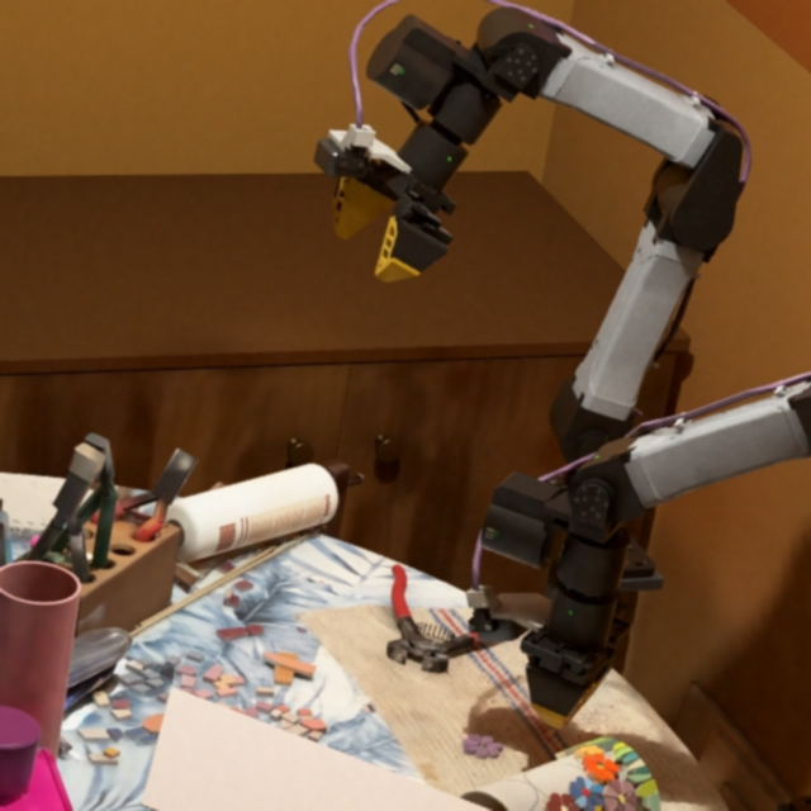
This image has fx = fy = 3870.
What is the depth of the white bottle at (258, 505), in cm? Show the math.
True size ~ 6.0 cm
Opposite edges: (252, 480), (268, 539)
Size in the image = sqrt((268 - 252)**2 + (539 - 480)**2) = 61 px
Distance = focal length * true size / size in the image = 3870 * 6.0 / 61 = 380.7 cm
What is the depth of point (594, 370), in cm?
383.7
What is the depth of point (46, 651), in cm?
326.7
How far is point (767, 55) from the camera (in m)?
4.531
